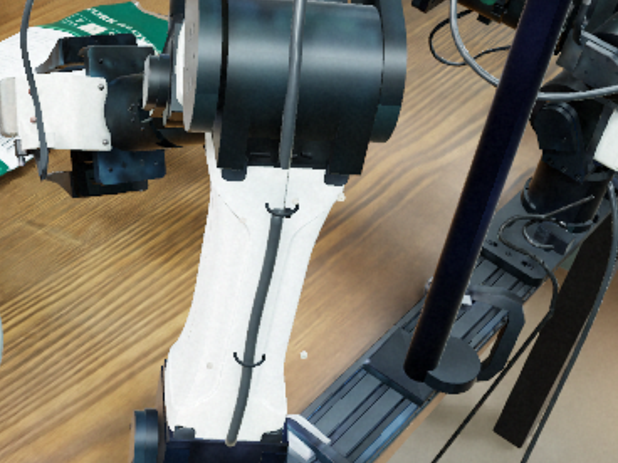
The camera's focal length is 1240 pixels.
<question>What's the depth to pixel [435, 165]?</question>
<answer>1177 mm</answer>
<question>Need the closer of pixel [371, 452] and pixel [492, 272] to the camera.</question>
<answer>pixel [371, 452]</answer>
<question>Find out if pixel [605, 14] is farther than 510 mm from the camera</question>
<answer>yep</answer>
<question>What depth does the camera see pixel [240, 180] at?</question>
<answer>555 mm</answer>
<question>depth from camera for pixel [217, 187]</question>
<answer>561 mm</answer>
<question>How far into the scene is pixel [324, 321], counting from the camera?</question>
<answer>1003 mm</answer>
